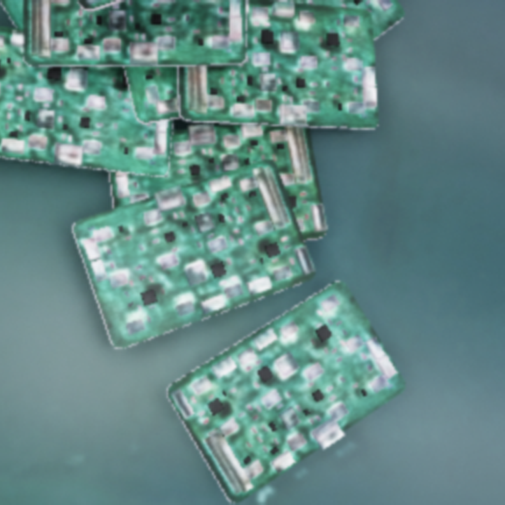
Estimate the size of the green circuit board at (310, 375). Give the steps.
Actual span: about 7.1 cm
Edges: (198, 447), (376, 335)
Span in pixels = sqrt((376 - 198)^2 + (447 - 335)^2) = 210 px
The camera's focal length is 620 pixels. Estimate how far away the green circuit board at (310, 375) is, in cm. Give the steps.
Distance = focal length * actual span / span in pixels = 620 * 7.1 / 210 = 21.0 cm
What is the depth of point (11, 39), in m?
0.20
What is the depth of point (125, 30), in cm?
20.1
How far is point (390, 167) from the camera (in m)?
0.23
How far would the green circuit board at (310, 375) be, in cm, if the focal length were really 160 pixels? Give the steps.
Distance = focal length * actual span / span in pixels = 160 * 7.1 / 210 = 5.4 cm
